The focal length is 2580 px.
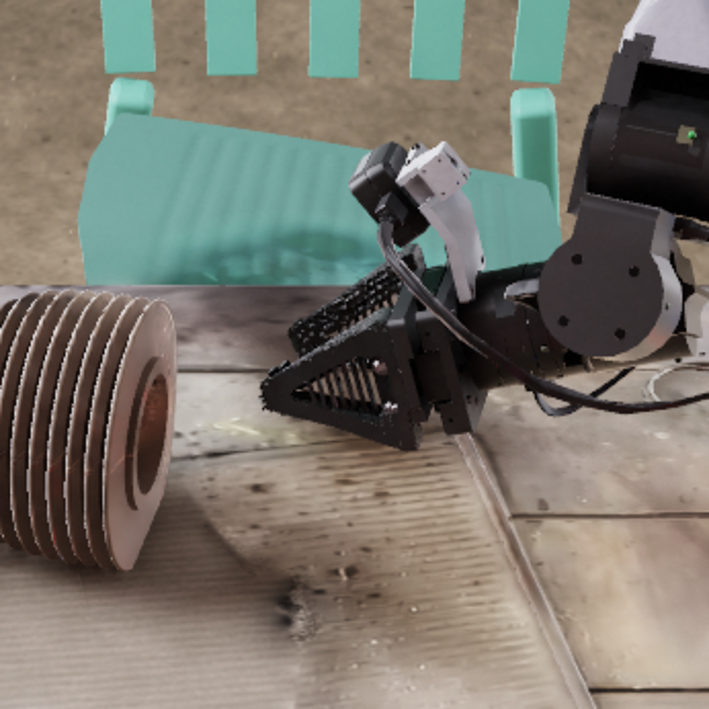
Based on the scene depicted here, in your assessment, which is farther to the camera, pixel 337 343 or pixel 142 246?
pixel 142 246

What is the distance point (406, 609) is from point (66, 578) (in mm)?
167

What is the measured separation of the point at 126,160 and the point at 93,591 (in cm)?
75.6

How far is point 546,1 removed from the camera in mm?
2078

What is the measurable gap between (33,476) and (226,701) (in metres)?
0.138

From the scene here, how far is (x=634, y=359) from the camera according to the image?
46.85 inches

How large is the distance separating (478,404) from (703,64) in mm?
194

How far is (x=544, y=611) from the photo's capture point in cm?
124.9

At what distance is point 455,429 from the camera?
122.2 cm

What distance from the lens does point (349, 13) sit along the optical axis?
2.080 meters

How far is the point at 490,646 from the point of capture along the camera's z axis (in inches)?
48.49

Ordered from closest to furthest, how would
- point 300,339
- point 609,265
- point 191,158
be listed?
point 609,265
point 300,339
point 191,158

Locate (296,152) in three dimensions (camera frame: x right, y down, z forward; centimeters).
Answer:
(-4.5, -15.5, 198.4)

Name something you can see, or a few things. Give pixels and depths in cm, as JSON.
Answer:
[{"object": "finned engine cylinder", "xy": [23, 416], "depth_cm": 120.7}]

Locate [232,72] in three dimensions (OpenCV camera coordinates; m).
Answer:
(-0.099, -0.229, 2.097)

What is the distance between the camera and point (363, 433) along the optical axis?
1234 millimetres

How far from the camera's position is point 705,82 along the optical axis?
48.16 inches

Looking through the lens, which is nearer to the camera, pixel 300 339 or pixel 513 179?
pixel 300 339
